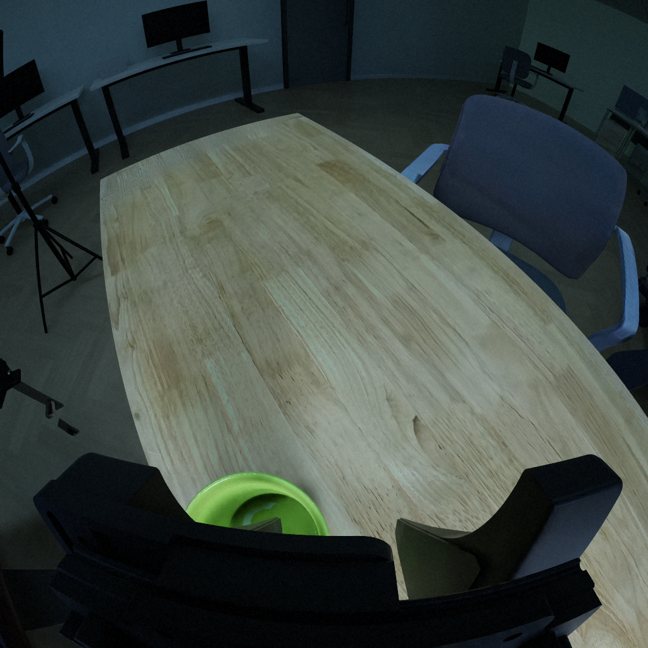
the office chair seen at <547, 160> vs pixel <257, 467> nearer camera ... Pixel <257, 467>
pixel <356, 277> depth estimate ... 37.2 centimetres
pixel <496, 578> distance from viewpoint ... 4.5 centimetres
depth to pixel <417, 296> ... 35.8 centimetres
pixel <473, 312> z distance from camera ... 34.7 centimetres
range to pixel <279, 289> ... 36.0 centimetres
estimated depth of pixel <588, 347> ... 32.1 centimetres
